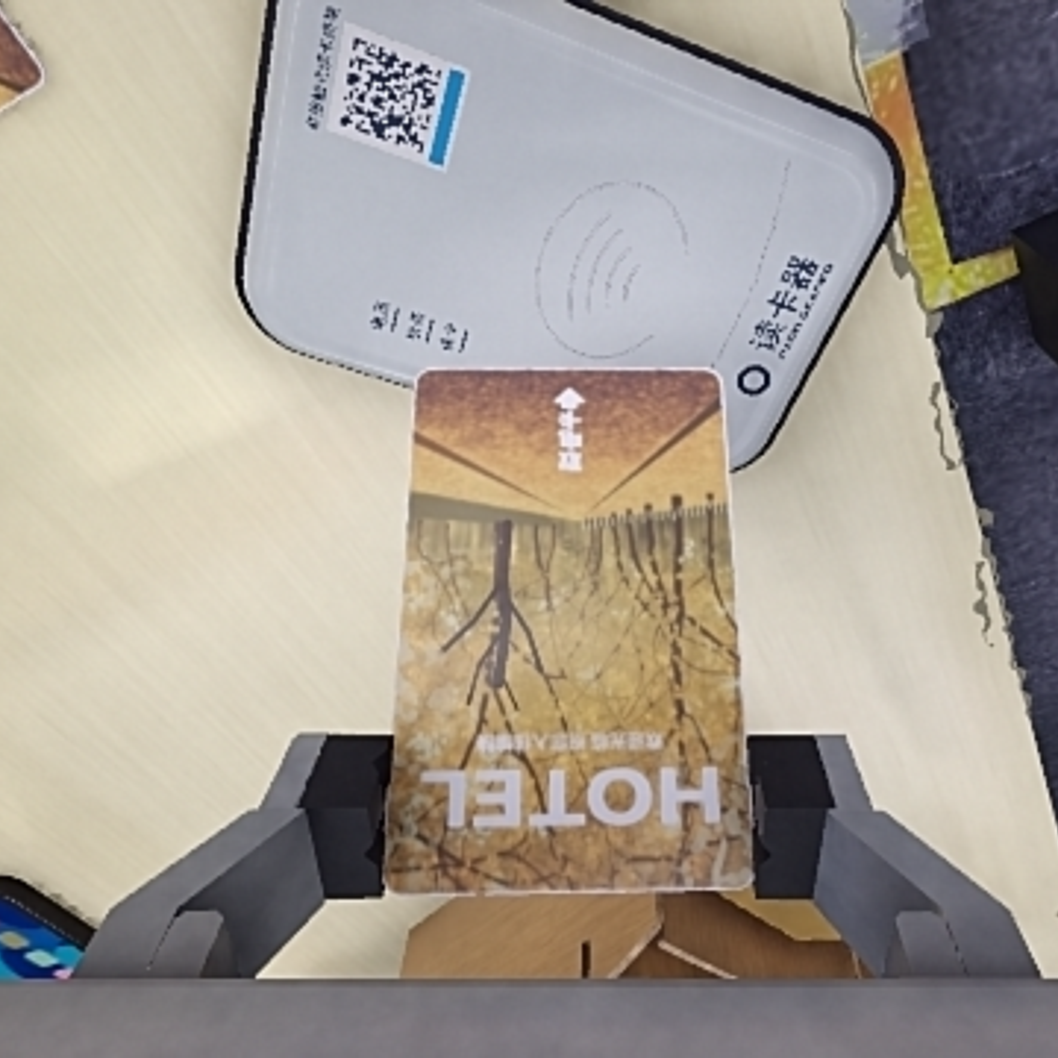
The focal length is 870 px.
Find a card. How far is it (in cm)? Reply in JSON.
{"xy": [598, 750], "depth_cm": 13.1}
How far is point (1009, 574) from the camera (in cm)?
120.5
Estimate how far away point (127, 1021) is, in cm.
8.1
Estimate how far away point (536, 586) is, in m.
0.14
